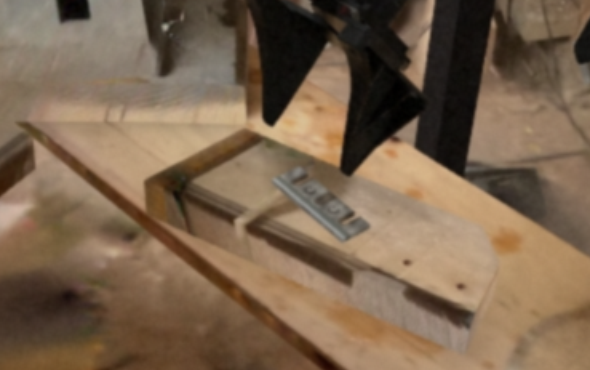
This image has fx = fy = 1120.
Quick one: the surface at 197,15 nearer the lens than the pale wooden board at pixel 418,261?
no
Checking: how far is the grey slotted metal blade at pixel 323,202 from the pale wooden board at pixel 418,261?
8.9 centimetres
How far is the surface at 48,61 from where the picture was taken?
95.7 centimetres
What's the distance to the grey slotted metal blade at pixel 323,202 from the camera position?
85.9 centimetres
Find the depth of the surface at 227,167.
89.4 centimetres
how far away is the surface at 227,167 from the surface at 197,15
22.2 centimetres
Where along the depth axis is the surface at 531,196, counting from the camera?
198.2 centimetres
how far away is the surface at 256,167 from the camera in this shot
89.5 centimetres
